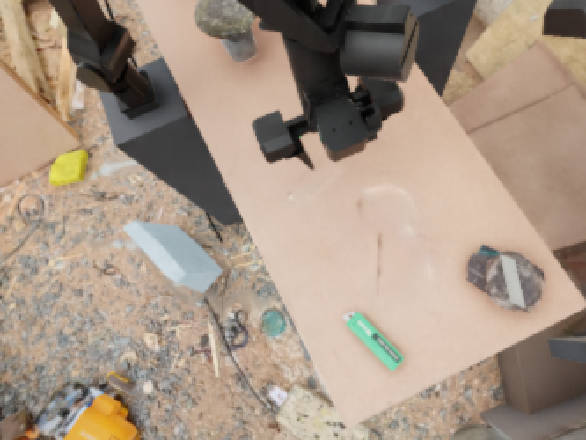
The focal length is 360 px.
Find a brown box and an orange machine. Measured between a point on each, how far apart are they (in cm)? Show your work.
Brown box: at (527, 76), depth ≈ 99.2 cm
Orange machine: at (87, 439), depth ≈ 94.5 cm
Offset across the image ≈ 154.2 cm
Depth offset = 99.2 - 94.5 = 4.7 cm
Straight-line distance = √(offset across the image² + depth offset²) = √(154.2² + 4.7²) = 154.3 cm
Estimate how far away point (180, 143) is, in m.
0.70
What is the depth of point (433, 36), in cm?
71.6
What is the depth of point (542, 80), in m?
0.98
